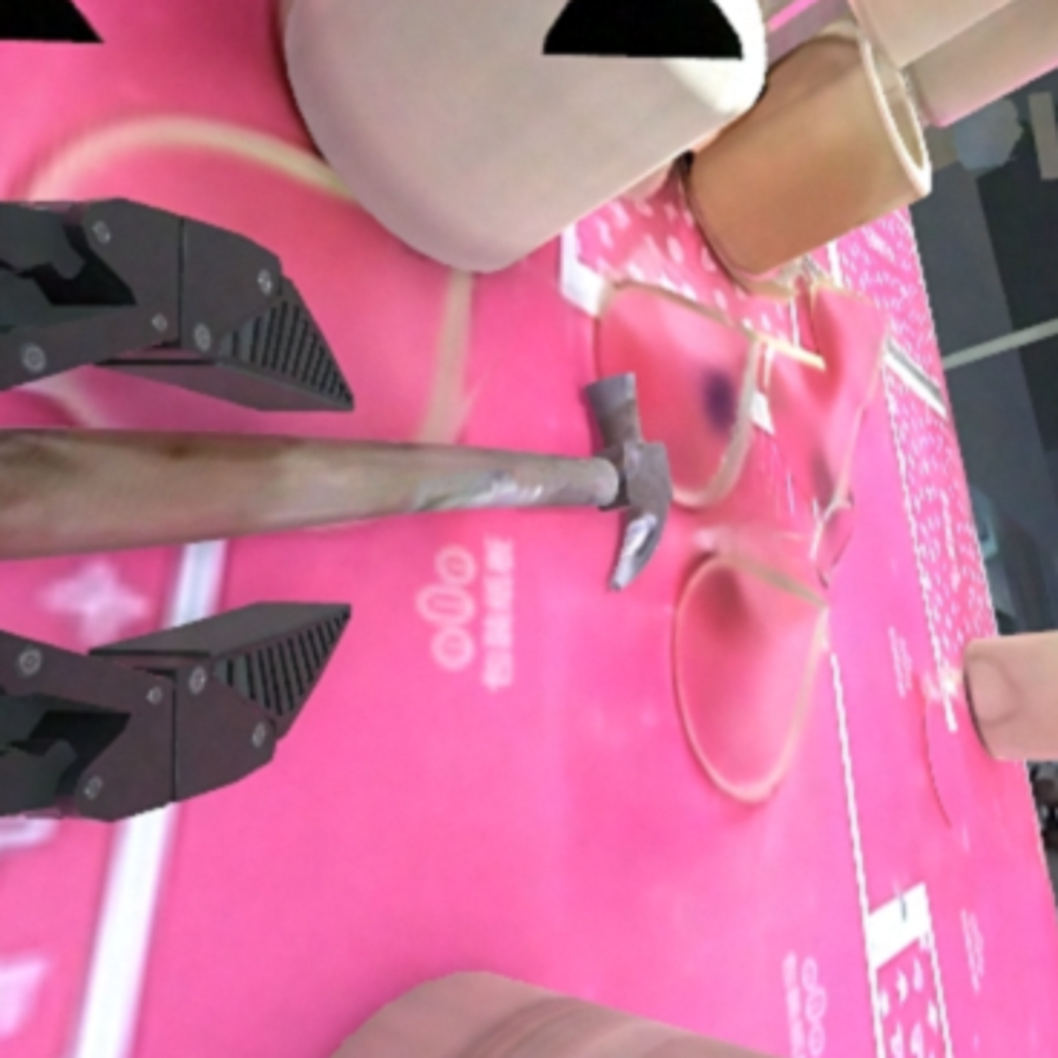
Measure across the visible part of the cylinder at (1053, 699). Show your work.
Actual span ≈ 12.0 cm
Opposite edges: (1053, 632), (1053, 758)
Span in the image = 758 − 632 = 126 px
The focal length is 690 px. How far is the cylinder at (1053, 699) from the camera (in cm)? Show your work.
Distance from the camera = focal length × actual span / span in the image = 690 × 12.0 / 126 = 65.7 cm
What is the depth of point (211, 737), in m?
0.133
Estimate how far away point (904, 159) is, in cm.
42.0
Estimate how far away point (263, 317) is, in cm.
14.9
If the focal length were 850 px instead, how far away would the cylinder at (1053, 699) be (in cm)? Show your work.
Distance from the camera = focal length × actual span / span in the image = 850 × 12.0 / 126 = 81.0 cm
